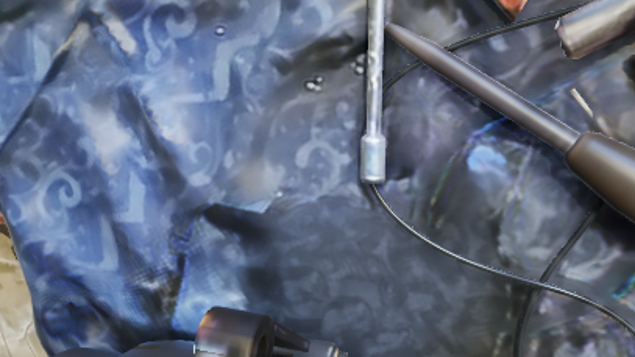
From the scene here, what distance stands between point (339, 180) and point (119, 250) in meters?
0.117

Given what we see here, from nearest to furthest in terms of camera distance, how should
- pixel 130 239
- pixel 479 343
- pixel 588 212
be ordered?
pixel 588 212, pixel 479 343, pixel 130 239

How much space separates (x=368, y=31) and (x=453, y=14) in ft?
0.110

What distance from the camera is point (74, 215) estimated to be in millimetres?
307

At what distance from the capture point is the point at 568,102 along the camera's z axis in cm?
24.1

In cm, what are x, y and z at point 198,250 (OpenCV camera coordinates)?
(-5.7, 3.4, 28.6)

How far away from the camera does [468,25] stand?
247 millimetres

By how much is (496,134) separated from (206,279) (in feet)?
0.480

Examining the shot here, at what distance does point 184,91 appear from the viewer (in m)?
0.283

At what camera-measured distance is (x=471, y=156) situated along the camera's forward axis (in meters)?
0.255

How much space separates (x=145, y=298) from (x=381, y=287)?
0.115 meters

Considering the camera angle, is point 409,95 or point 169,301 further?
point 169,301

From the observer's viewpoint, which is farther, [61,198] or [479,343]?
[61,198]

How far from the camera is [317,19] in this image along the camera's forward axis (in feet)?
0.836

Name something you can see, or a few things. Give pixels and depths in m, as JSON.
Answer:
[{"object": "short metallic cylinder", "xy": [609, 11], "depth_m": 0.211}]

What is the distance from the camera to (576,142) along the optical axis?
23.1 centimetres

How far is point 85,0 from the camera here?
0.947 feet

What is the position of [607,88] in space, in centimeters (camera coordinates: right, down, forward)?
(10.8, -3.3, 23.5)
